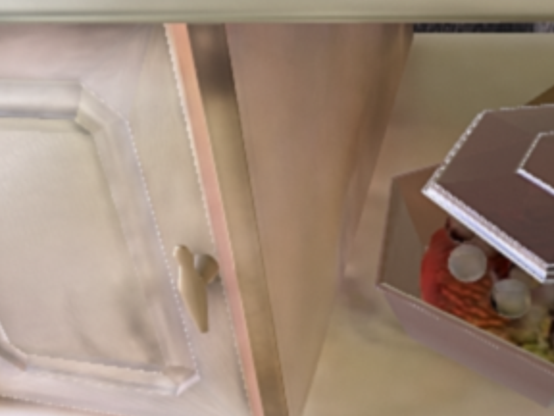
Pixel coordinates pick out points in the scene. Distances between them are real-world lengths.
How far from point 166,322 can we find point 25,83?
16.0cm

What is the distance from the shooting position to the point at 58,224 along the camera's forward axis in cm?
39.0

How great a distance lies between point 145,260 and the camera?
39.4cm

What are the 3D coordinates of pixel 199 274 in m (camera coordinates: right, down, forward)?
(-0.040, 0.034, 0.365)

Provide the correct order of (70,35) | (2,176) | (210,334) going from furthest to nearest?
(210,334), (2,176), (70,35)

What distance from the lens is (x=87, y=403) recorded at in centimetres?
49.4

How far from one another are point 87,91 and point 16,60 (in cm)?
3.4

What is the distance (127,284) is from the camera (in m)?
0.405

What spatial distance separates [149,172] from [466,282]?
26.9 cm

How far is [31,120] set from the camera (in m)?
0.350

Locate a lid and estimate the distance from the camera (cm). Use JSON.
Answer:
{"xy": [545, 160], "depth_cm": 54.3}

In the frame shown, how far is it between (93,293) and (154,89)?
0.504 ft

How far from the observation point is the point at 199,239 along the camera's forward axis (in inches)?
14.49

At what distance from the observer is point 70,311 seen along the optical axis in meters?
0.435

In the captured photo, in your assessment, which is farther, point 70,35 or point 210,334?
point 210,334

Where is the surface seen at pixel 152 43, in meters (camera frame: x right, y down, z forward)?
(-0.053, -0.070, 0.304)

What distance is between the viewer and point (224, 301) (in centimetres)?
39.2

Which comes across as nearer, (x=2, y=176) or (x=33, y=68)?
(x=33, y=68)
